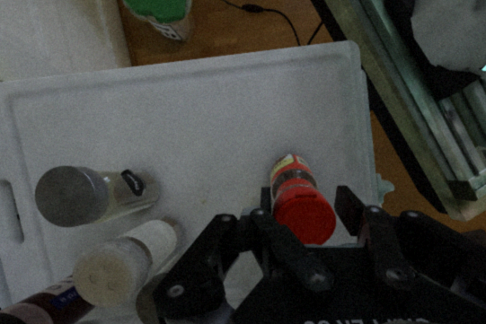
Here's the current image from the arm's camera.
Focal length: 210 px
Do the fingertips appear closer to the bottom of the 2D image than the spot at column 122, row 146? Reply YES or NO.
YES.
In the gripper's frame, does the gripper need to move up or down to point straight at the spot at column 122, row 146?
To aim directly at the spot at column 122, row 146, the end effector must shift, in its own frame, up.
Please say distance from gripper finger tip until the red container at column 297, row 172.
Something like 2.5 cm.
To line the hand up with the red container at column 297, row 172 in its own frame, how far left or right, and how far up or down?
It's 0.1 cm left and 1.1 cm up in the gripper's frame.
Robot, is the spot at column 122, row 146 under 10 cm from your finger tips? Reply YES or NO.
NO
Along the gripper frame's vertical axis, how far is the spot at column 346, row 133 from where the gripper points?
In the tool frame, the vertical correction needed to align with the spot at column 346, row 133 is 3.2 cm up.
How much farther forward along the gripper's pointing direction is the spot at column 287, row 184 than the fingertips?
0.9 cm forward.
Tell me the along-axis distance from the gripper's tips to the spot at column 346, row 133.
That'd be 10.5 cm.
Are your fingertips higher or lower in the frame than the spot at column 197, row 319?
The fingertips are higher in the frame.
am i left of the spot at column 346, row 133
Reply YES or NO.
YES
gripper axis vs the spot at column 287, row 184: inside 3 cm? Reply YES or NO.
YES
